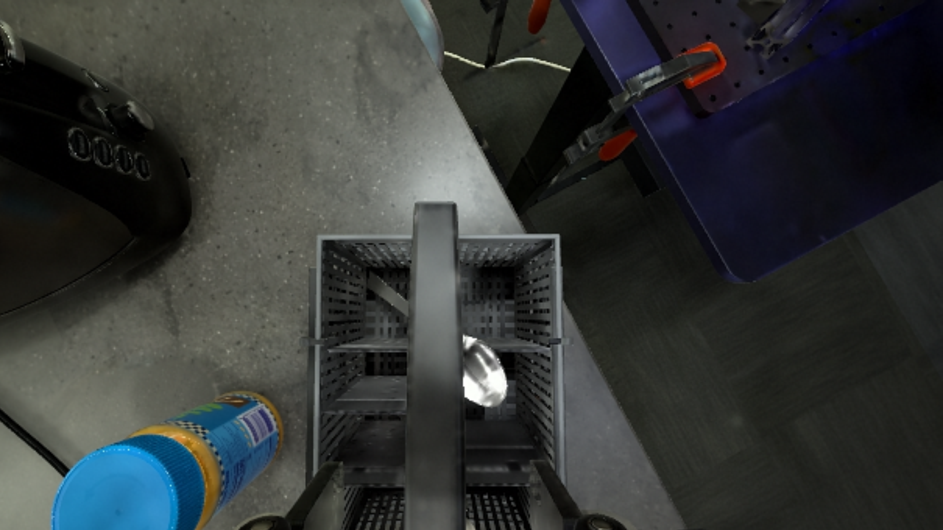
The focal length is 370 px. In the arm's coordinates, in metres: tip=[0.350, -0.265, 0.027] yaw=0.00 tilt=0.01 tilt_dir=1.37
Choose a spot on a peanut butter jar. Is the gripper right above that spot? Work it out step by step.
Peanut butter jar: at (220, 438)
Where the gripper would land: (439, 402)
Offset right in the picture ≈ -0.146 m
Offset up in the picture ≈ -0.027 m
Picture right, in the arm's axes = (cos(yaw), sin(yaw)) = (cos(0.00), sin(0.00)) = (1.000, 0.000)
Picture up, in the arm's axes = (-sin(yaw), cos(yaw)) = (0.000, 1.000)
Move = offset right × picture right + offset up × picture up = -0.146 × (1.000, 0.000) + (-0.027) × (0.000, 1.000) = (-0.146, -0.027) m
New position = tip + move = (0.350, -0.265) + (-0.146, -0.027) = (0.204, -0.292) m
Length of the move = √((-0.146)² + (-0.027)²) = 0.148 m
Lined up (within 0.02 m)? 0.148 ≥ 0.02, so no
